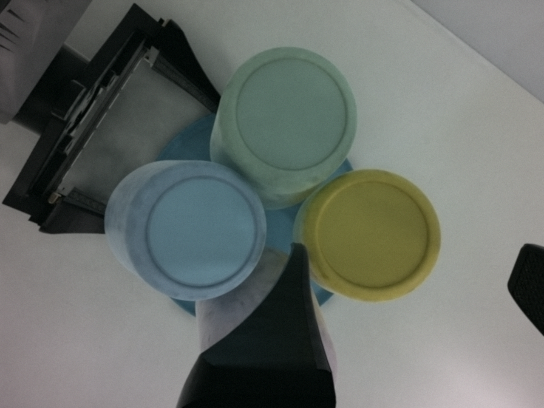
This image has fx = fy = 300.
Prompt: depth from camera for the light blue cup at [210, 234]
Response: 115 millimeters

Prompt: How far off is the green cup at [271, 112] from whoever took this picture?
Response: 116 millimeters

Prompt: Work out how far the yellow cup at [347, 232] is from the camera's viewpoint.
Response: 127 millimeters

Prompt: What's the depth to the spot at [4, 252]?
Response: 226 millimeters

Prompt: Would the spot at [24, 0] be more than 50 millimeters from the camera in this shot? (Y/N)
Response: Y

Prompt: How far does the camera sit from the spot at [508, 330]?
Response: 298 millimeters

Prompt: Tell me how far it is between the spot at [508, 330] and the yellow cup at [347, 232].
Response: 289 millimeters

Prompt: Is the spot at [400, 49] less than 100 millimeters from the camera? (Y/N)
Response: N

